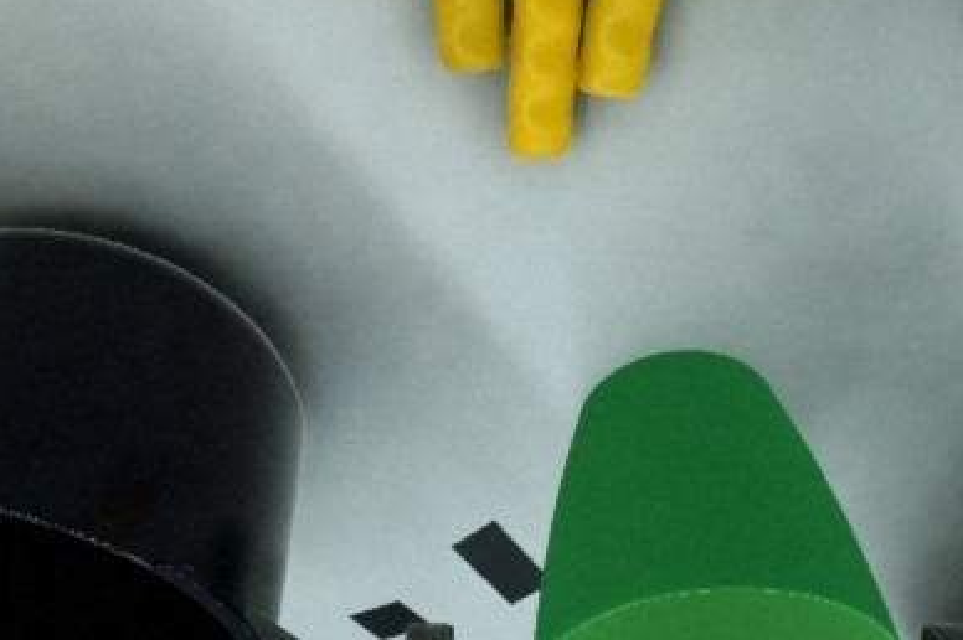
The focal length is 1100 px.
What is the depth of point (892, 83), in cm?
21.2
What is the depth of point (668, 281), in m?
0.251
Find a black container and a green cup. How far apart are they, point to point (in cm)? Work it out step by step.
Black container: at (63, 546), depth: about 30.6 cm
Green cup: at (768, 636), depth: about 27.2 cm
Difference across the image: about 18.7 cm
Depth difference = 30.6 - 27.2 = 3.4 cm
Total distance = sqrt(difference across the image^2 + depth difference^2) = sqrt(18.7^2 + 3.4^2) = 19.0 cm
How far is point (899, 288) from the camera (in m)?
0.251
